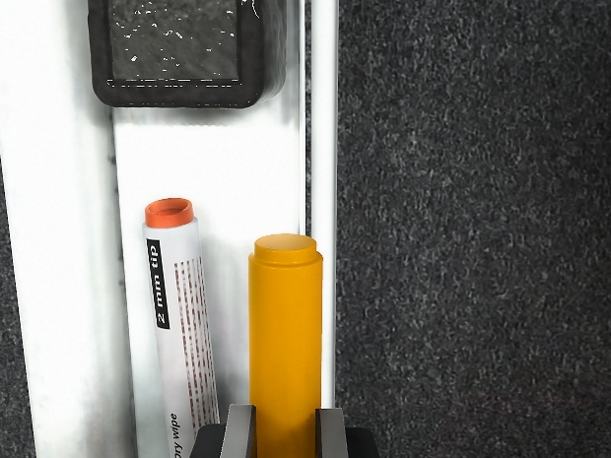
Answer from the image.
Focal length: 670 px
Given the gripper's current pointing direction, how far ahead of the fingertips is the white marker near (182, 245)?

about 3.5 cm

For alignment with the white marker near (182, 245), how should the TCP move sideways and vertically in the tool frame?

3.2 cm left, 4.4 cm up

